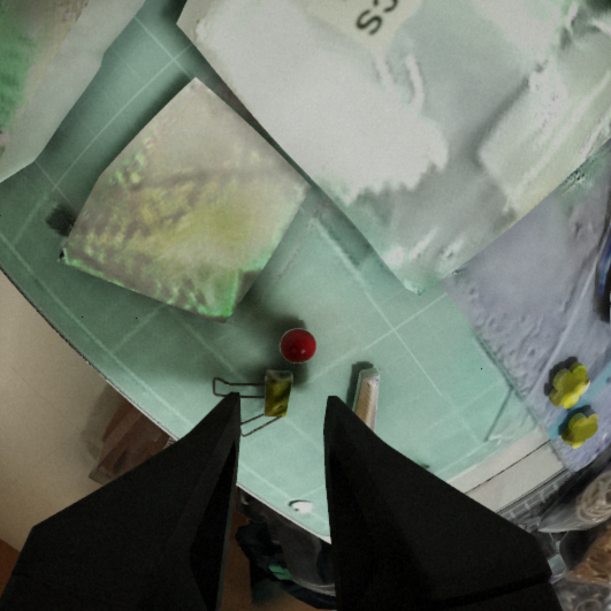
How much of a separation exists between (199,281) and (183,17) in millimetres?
64

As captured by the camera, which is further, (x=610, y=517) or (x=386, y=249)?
(x=610, y=517)

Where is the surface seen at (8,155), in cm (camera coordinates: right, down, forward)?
(-6.5, -3.2, 6.1)

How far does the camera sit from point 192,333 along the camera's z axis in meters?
0.114

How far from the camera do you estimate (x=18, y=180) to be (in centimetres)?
8.8

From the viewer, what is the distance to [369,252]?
10.5 centimetres

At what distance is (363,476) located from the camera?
6.5 centimetres

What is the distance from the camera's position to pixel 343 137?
71 millimetres

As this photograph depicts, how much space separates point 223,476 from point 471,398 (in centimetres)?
9.3

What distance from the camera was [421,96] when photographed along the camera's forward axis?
63 millimetres

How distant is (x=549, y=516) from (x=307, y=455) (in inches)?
6.39

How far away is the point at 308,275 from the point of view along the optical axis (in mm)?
107

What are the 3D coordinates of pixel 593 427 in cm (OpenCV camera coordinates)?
(13.5, 5.8, 13.7)

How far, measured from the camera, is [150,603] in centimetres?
3.2

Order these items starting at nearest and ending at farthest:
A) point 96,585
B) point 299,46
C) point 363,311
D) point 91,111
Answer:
1. point 96,585
2. point 299,46
3. point 91,111
4. point 363,311

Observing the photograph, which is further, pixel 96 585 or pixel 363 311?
pixel 363 311

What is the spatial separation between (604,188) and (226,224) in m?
0.121
